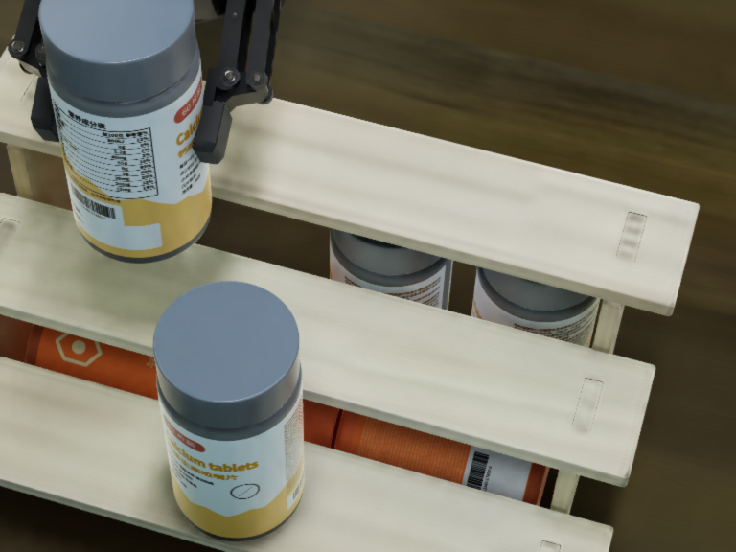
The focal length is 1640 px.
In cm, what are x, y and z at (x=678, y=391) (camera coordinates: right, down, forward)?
(14.2, 5.3, 74.8)

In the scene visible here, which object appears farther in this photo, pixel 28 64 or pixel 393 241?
pixel 393 241

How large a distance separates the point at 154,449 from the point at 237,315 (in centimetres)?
11.5

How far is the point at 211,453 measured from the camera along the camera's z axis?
0.592 metres

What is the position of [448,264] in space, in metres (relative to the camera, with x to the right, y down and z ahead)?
(0.034, -0.005, 0.691)

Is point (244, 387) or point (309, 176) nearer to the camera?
point (244, 387)

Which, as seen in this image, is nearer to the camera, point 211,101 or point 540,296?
point 211,101

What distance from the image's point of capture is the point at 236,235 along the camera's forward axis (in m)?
0.797

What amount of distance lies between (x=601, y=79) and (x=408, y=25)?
108 millimetres

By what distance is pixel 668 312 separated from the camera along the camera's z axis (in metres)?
0.631

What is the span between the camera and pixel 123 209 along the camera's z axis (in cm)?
59.1

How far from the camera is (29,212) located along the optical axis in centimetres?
69.7

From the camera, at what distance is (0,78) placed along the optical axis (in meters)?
0.691

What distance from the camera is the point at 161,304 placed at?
670mm

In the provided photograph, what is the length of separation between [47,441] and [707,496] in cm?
28.5

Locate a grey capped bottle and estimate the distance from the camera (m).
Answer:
[241,494], 0.617 m

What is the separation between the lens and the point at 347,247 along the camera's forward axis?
26.44 inches

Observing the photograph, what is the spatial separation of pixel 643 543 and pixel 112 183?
0.928 ft
